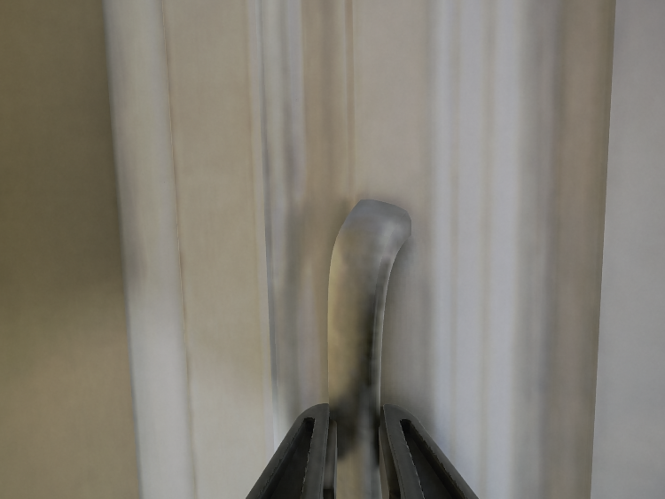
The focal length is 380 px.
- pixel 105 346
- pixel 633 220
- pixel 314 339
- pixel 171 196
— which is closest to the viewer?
pixel 633 220

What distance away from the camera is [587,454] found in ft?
0.244

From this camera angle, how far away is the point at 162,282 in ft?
0.627

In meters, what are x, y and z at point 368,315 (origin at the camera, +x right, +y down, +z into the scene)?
(0.008, 0.014, 0.080)

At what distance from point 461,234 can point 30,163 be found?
0.194 meters

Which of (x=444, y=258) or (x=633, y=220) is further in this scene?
(x=444, y=258)

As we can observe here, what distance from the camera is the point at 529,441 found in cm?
8.4

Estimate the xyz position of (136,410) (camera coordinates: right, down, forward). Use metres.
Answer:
(-0.113, 0.093, 0.215)

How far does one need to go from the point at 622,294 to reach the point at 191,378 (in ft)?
0.456

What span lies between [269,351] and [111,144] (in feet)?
0.510

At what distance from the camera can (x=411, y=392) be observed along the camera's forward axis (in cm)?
9.3

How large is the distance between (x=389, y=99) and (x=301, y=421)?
0.076m

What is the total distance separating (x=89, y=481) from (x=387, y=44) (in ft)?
0.818

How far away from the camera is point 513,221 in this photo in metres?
0.081

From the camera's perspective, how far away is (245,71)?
114 millimetres

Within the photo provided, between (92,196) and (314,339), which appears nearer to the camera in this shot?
(314,339)

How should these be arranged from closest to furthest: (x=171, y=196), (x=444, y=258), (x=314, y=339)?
(x=444, y=258) < (x=314, y=339) < (x=171, y=196)

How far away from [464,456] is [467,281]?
42mm

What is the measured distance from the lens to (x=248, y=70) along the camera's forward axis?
11.3 cm

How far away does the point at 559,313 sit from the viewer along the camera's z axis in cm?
7.7

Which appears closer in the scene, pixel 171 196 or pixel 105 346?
pixel 171 196

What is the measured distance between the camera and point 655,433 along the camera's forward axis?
0.067 m

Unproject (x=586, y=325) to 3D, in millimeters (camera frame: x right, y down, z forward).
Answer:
(49, 15, 73)
